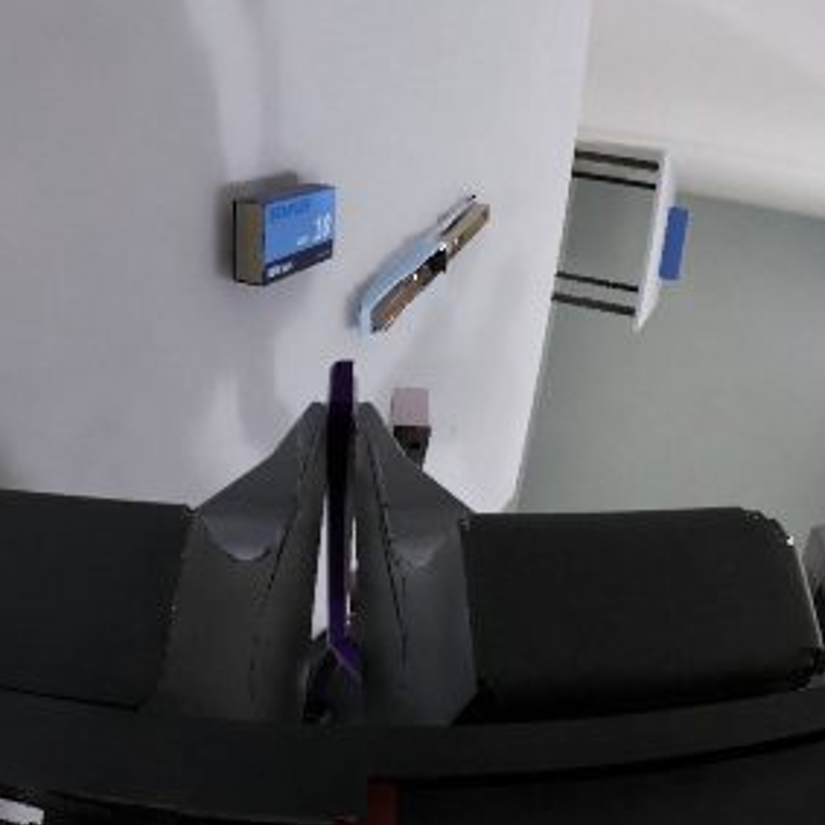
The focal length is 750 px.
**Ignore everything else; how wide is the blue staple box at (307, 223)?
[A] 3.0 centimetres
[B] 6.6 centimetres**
A

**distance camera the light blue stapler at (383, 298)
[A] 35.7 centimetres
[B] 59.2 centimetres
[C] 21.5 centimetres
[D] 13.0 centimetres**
A

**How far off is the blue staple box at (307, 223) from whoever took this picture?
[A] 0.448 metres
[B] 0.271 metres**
B

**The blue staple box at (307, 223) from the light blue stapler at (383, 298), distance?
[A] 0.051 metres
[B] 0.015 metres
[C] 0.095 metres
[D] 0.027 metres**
C

